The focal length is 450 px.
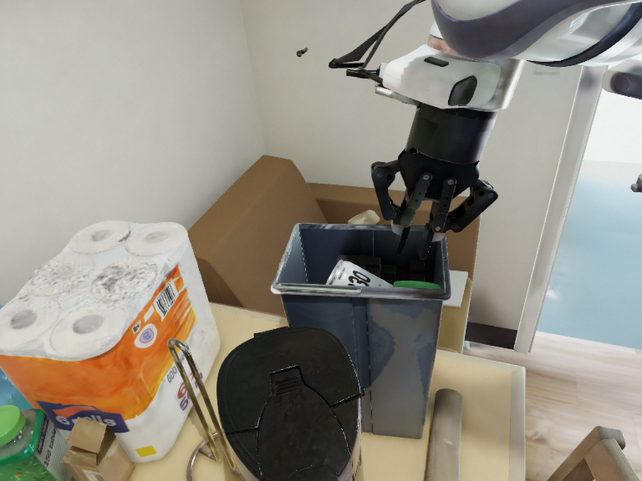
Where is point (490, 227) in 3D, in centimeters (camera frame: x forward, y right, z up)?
(156.5, 58.7, 4.5)

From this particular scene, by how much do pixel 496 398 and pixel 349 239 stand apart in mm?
418

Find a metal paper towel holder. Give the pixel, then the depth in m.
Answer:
[185,351], 0.573 m

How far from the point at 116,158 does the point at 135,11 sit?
33.4 centimetres

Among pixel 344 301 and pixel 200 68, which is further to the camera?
pixel 200 68

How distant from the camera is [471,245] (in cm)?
148.0

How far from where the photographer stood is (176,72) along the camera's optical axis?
1.175 metres

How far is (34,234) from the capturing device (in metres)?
0.858

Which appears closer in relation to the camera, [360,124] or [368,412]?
[368,412]

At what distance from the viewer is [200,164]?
4.342ft

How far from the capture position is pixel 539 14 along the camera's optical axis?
9.42 inches

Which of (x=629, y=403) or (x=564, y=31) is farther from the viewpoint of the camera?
(x=629, y=403)

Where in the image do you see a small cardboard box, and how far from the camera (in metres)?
(88, 463), 0.677 metres

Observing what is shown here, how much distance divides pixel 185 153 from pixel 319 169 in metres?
0.556

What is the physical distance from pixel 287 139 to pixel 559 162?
0.891 meters

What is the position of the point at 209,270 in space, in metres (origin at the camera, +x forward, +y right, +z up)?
(1.140, -0.282, -0.077)

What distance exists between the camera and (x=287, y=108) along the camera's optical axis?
5.136 feet

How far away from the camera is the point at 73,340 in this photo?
0.620 meters

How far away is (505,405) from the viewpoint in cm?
80.6
